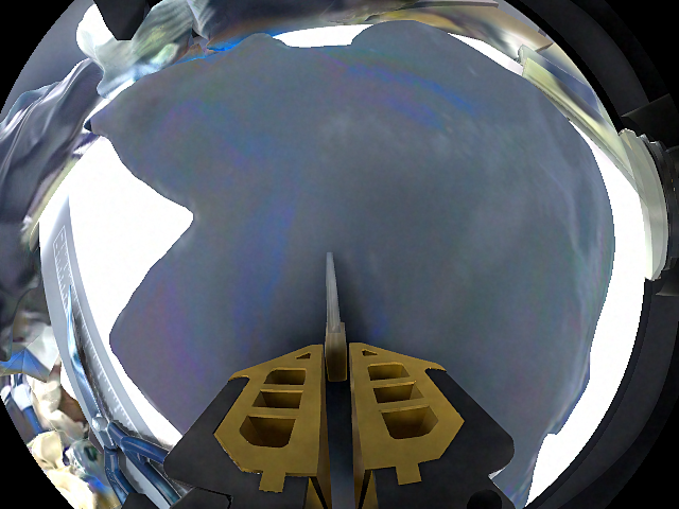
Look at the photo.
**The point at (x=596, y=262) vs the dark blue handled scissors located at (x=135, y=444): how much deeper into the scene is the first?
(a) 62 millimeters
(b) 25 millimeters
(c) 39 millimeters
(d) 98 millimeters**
(b) 25 millimeters

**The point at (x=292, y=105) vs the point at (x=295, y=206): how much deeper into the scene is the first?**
20 millimeters

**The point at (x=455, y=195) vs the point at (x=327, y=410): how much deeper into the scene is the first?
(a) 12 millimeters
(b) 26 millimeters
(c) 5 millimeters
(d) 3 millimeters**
(b) 26 millimeters

